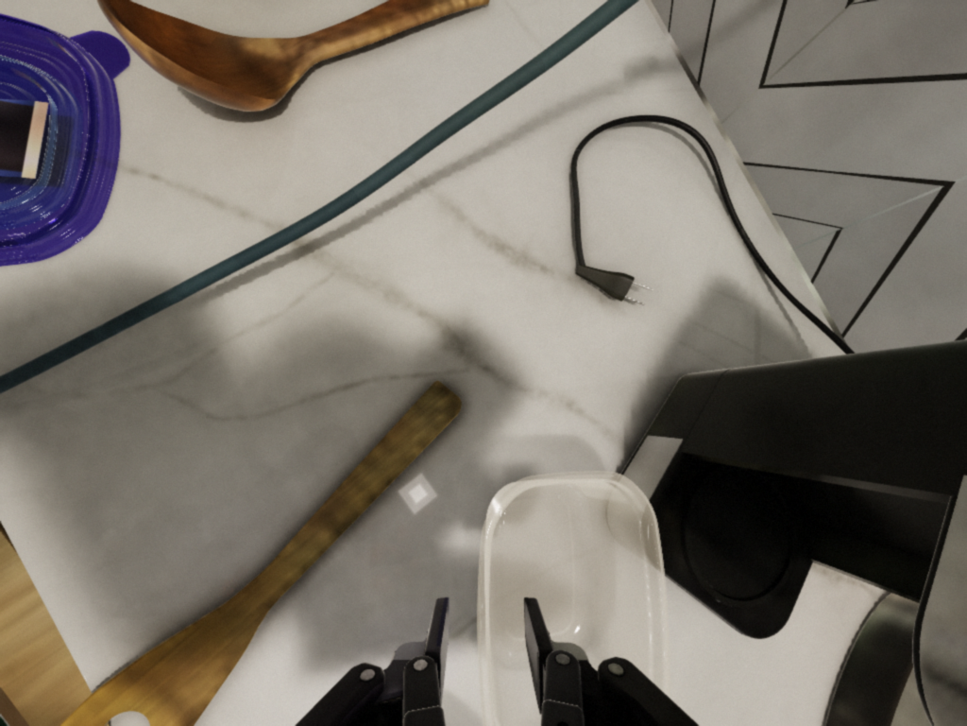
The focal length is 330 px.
what in-plane offset gets the end effector aligned with the purple lunch box lid at (92, 57) in the wrist cam view
No need to be exact. Don't use digits. -> Left twenty-seven centimetres and up thirty-four centimetres
what in-plane offset gets the end effector aligned with the black power cord at (614, 283) in the wrist cam view
No need to be exact. Don't use digits. -> Right eleven centimetres and up twenty centimetres
what in-plane offset gets the end effector aligned with the spot at (499, 205) in the wrist cam view
No need to be exact. Don't use digits. -> Right one centimetre and up twenty-seven centimetres
what in-plane offset gets the end effector aligned with the dark wooden ladle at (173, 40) in the wrist cam view
No need to be exact. Don't use digits. -> Left twenty-one centimetres and up thirty-four centimetres
what in-plane offset gets the end effector aligned with the light wooden slotted spatula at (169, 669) in the wrist cam view
No need to be exact. Don't use digits. -> Left eighteen centimetres and down four centimetres
what in-plane offset gets the end effector aligned with the spot at (545, 297) in the wrist cam view
No need to be exact. Don't use digits. -> Right five centimetres and up nineteen centimetres
is the spot at (36, 419) more right than the gripper fingers
Yes or no? -> No
What forward advance puts the fingertips level with the light wooden slotted spatula? No need to be exact. Don't use digits. -> Three centimetres
